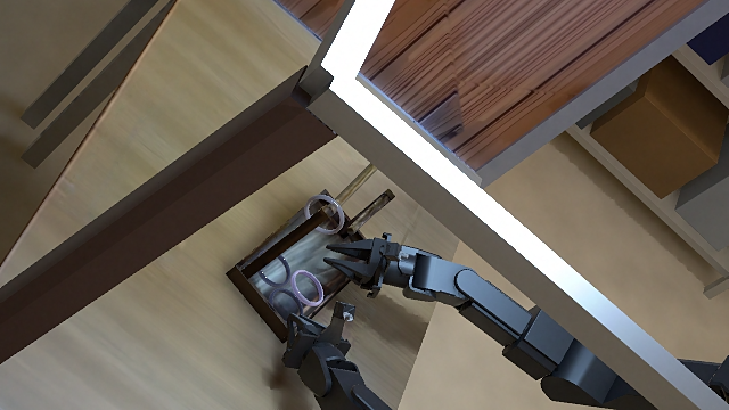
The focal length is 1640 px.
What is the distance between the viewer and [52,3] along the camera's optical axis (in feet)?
12.507

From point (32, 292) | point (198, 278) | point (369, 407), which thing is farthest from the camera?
point (198, 278)

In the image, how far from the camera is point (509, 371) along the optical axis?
419.8 cm

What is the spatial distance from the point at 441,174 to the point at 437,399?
7.635 feet

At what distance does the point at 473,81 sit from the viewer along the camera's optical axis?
3197 millimetres

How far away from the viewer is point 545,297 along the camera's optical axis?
1764 millimetres

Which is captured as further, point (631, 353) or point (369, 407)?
point (369, 407)

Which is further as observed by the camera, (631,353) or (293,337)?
(293,337)

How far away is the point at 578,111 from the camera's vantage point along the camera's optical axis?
10.352 ft

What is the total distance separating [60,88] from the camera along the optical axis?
349.0cm

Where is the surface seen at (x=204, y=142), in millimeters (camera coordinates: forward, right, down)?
(1819, -178, -69)

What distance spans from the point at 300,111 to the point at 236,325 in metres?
1.030

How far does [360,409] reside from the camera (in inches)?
98.59

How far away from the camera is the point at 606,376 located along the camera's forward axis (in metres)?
2.798

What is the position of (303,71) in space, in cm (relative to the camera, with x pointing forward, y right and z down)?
(171.9, -6.4, -14.0)

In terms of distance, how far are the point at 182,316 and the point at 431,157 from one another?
3.246 feet

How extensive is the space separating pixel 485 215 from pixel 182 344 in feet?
3.191
